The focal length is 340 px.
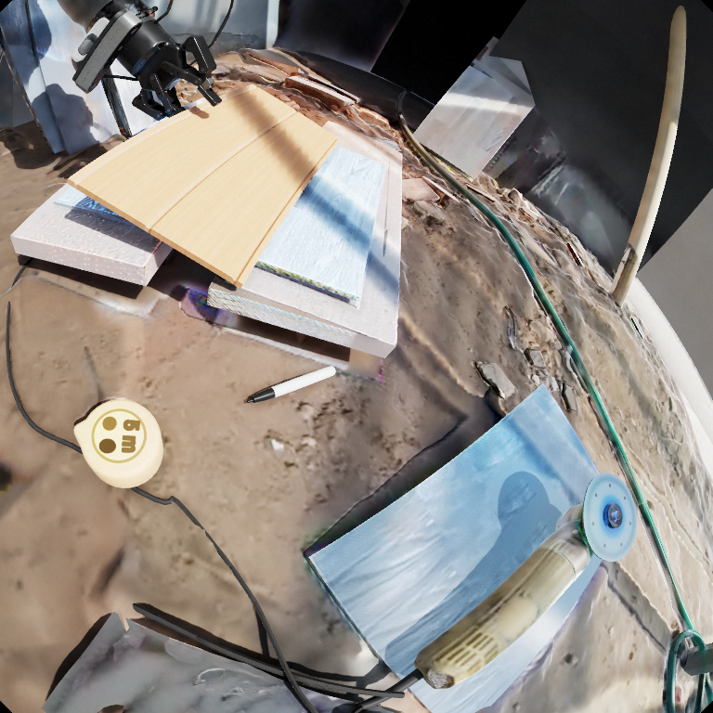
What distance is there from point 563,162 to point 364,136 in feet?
3.050

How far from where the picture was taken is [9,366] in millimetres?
213

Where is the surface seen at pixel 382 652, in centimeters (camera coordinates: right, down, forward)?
(2.2, 25.9, 22.0)

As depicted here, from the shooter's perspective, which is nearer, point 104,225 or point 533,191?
point 104,225

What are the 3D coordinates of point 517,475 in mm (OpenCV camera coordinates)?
(190, 141, 356)

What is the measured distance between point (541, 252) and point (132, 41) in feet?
3.542

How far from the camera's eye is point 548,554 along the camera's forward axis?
0.257 metres

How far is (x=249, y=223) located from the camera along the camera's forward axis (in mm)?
330

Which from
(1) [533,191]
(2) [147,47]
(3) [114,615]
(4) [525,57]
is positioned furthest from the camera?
(1) [533,191]

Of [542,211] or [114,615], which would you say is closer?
[114,615]

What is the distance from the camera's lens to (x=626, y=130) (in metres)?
0.838

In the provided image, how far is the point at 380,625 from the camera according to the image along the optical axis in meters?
0.235

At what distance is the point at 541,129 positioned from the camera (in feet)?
3.249

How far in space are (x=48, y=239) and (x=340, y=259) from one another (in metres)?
0.335

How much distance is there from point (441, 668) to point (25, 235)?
0.580 meters

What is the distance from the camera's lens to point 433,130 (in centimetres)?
100.9

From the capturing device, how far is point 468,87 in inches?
36.46
